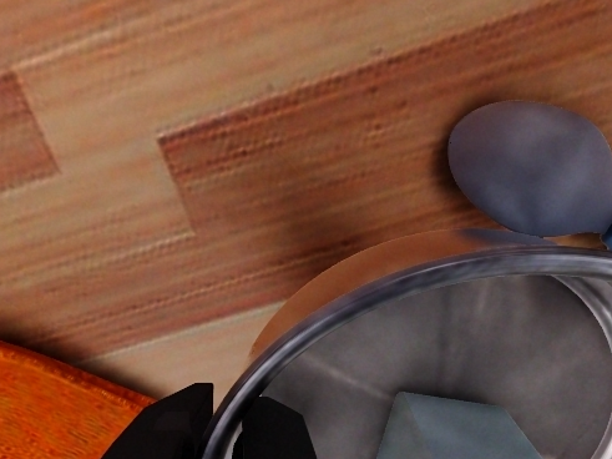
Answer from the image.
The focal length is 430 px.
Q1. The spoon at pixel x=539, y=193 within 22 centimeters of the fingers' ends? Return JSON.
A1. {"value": true}

